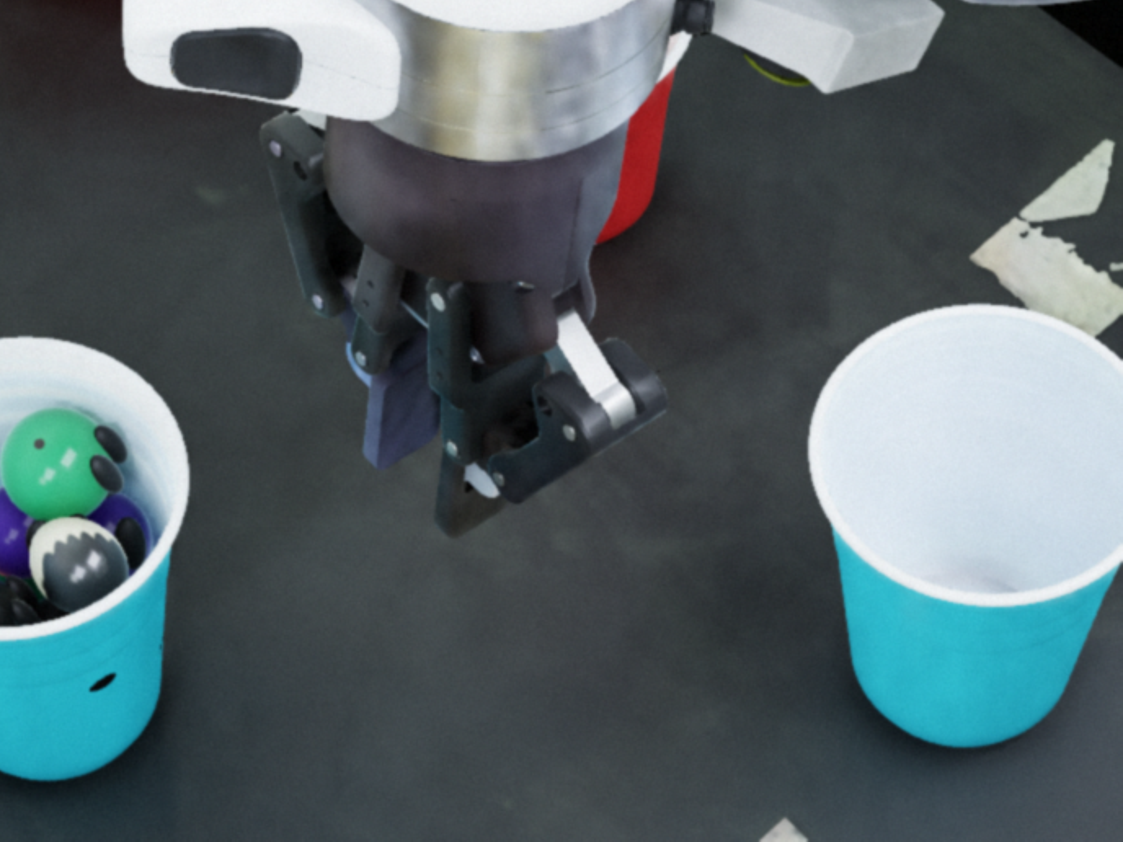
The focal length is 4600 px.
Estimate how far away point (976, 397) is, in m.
1.306
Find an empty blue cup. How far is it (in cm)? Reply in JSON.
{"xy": [970, 578], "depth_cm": 136.4}
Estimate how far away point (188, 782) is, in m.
1.334
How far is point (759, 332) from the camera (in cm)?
141.7
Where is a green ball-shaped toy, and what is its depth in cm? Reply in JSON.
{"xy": [33, 467], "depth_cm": 127.5}
